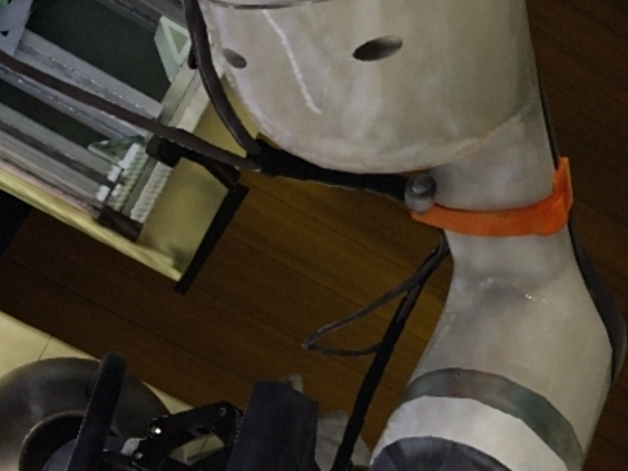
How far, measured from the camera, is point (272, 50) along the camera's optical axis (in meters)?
0.33

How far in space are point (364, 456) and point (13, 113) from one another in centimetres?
42.8

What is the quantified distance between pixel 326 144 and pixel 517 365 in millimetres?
183

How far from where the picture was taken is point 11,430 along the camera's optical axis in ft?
2.32

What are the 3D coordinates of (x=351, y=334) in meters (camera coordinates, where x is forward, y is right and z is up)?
(2.002, 0.073, -0.195)

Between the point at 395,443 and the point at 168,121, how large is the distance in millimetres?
554

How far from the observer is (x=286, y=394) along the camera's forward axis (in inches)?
20.72

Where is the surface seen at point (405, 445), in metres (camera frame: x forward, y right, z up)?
(0.453, 0.041, -0.094)

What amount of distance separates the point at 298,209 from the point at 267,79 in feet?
5.70

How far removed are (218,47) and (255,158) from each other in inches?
3.41

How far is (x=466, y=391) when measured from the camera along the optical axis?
463 mm

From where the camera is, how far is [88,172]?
35.72 inches

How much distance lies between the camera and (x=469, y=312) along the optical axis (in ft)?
1.69

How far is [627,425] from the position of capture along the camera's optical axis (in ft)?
7.00

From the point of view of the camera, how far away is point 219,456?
2.046 ft

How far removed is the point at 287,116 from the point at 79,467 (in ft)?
1.15

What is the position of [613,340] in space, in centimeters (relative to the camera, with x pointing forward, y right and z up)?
(52.1, 15.3, -5.4)

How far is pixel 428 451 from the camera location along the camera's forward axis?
445 mm
